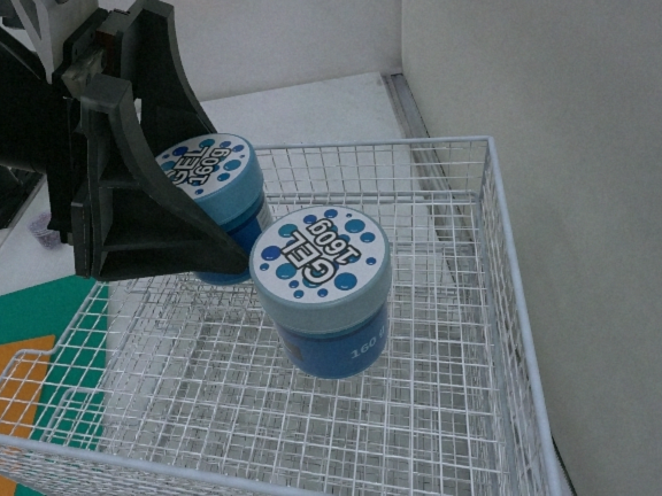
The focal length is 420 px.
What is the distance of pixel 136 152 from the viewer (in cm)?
16.4

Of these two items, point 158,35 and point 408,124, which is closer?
point 158,35

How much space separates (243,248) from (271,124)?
0.660m

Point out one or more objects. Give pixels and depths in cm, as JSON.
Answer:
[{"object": "white wire desk organizer", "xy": [68, 471], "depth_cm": 20.4}]

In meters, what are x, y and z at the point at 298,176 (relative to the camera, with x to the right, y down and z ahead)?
(-0.057, -0.121, 0.714)

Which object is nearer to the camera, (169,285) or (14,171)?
(169,285)

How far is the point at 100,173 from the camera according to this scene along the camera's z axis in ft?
0.542

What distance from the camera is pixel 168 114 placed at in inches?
9.55

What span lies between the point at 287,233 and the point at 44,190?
31.53 inches

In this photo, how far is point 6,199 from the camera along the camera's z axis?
2.455ft

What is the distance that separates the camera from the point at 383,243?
0.644 ft

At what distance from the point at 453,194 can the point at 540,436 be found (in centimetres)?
19.7

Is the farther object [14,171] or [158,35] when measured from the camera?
[14,171]

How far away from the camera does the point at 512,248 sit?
0.213 meters

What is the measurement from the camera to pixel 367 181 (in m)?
0.680

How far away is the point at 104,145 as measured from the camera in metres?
0.162

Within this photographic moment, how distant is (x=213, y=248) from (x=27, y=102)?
0.345 feet

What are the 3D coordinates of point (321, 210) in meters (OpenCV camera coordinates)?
(-0.005, -0.019, 0.218)
